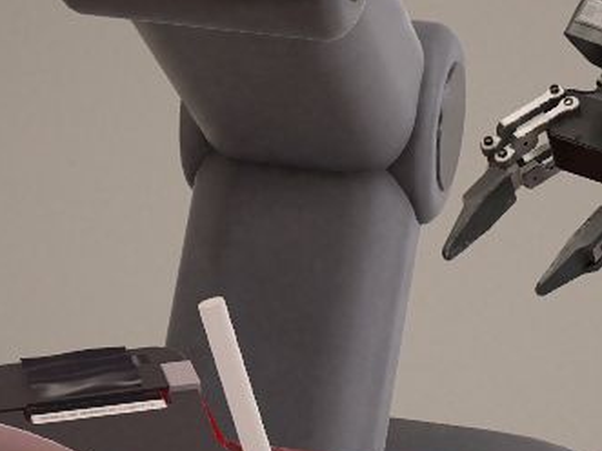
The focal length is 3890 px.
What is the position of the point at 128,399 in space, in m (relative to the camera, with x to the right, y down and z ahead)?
(-0.091, 0.092, 2.061)

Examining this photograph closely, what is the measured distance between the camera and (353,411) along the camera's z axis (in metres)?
2.852

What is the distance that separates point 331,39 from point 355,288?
0.369m

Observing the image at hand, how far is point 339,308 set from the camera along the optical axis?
112.76 inches

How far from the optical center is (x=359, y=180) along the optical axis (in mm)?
2888

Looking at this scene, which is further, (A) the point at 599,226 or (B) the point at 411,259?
(B) the point at 411,259

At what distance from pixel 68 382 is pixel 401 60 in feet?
2.574

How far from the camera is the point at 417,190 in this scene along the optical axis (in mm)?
2902

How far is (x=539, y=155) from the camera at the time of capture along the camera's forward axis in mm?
2079

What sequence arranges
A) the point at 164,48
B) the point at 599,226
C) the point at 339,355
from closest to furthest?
the point at 599,226, the point at 164,48, the point at 339,355

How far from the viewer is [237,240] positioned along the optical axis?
9.483ft

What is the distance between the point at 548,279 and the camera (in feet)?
6.502

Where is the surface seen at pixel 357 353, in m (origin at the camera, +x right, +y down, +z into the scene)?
(0.041, 0.094, 2.861)

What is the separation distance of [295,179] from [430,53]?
5.41 inches

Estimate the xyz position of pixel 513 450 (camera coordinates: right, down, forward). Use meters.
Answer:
(0.170, 0.180, 3.106)

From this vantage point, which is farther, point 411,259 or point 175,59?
point 411,259

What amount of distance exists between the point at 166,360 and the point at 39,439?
615mm

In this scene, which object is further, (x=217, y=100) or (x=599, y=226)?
(x=217, y=100)

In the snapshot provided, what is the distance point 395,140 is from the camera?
285.8 centimetres

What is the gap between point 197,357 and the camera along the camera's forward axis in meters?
2.872

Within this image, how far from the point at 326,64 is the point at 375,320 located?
0.285m

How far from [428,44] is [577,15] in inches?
35.01

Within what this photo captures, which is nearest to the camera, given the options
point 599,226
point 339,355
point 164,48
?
point 599,226
